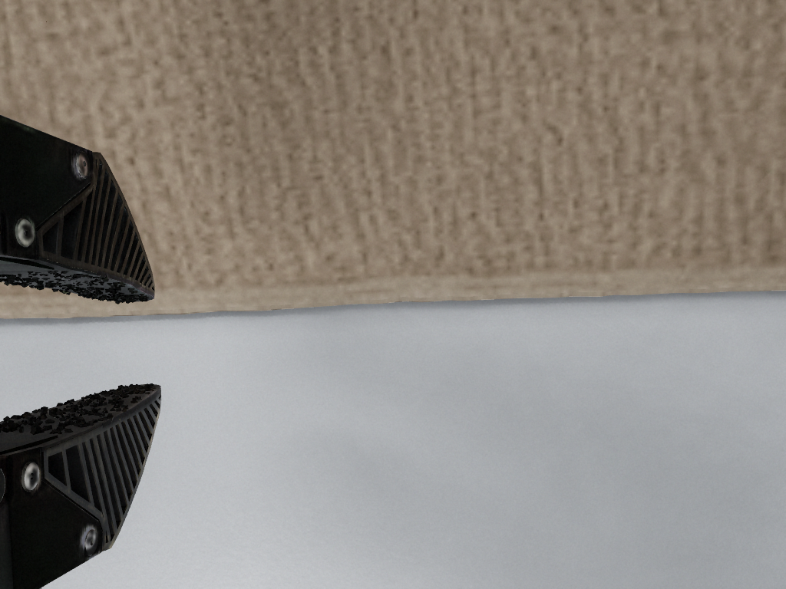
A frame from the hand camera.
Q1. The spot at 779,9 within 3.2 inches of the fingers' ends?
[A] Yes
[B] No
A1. [B] No

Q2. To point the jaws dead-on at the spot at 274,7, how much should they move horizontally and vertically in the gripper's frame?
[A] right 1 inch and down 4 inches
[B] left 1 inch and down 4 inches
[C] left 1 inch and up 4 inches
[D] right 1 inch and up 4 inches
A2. [D] right 1 inch and up 4 inches

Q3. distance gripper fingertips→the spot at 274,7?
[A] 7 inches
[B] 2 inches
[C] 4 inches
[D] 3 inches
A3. [C] 4 inches

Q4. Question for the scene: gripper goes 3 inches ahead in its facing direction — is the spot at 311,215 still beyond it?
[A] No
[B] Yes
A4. [A] No

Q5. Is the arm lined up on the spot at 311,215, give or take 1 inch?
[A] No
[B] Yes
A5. [A] No

